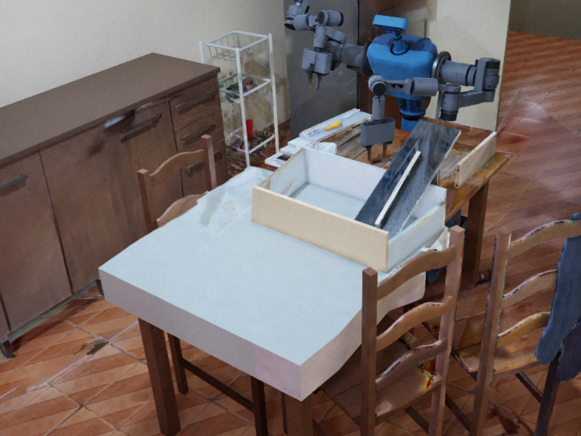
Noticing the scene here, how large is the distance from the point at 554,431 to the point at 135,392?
1.675m

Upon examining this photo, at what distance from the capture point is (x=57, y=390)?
114.64 inches

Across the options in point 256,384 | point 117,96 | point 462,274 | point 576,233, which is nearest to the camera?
point 576,233

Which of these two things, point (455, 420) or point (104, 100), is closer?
point (455, 420)

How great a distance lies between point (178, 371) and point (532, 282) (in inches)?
57.25

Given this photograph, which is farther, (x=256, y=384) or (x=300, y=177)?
(x=300, y=177)

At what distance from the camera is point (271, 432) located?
104.89 inches

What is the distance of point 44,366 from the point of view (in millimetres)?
3042

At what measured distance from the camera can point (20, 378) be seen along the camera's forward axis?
2.987m

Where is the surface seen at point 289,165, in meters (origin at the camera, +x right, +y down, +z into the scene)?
(-0.004, -0.195, 2.548)

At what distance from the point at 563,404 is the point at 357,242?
4.034 feet

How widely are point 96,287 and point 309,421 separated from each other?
1.804m

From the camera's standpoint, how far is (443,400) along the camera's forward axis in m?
2.291

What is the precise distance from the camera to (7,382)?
2968 millimetres

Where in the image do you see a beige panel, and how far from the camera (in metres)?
(468,161), 2.619 metres

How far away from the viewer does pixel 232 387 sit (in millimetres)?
2879

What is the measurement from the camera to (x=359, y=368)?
225.7 centimetres

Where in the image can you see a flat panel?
[390,191]

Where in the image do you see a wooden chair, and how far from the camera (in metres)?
(509, 332), 2.147 metres

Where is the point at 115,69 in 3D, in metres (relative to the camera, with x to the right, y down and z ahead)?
(-0.937, -0.795, 3.672)
